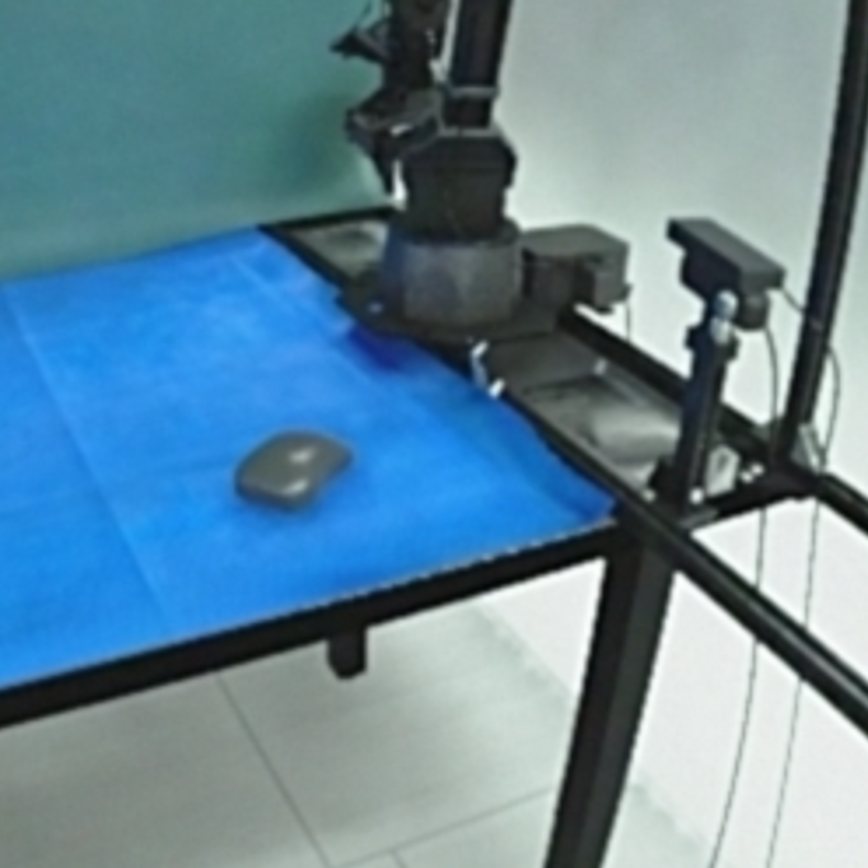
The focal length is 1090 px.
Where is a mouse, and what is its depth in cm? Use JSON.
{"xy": [257, 477], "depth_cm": 76.5}
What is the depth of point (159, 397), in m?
0.935
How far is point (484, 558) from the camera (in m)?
0.728
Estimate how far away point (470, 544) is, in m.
0.739
